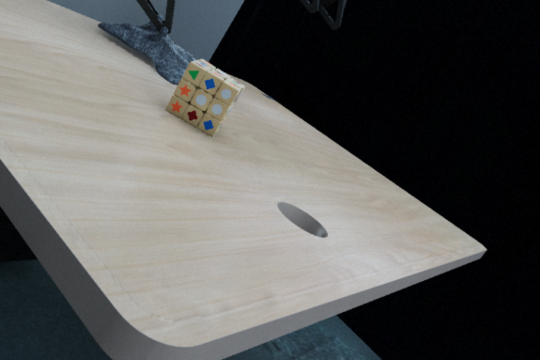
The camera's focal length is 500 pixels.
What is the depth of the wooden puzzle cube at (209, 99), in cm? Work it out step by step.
Physical size: about 6.1 cm
Endpoints: (179, 82), (230, 111)
Apparent size = sqrt((230 - 179)^2 + (111 - 82)^2) = 59 px
Depth = focal length * physical size / apparent size = 500 * 6.1 / 59 = 51.7 cm
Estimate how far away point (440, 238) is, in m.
0.70
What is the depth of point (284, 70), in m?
2.26
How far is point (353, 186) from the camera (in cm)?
69.6
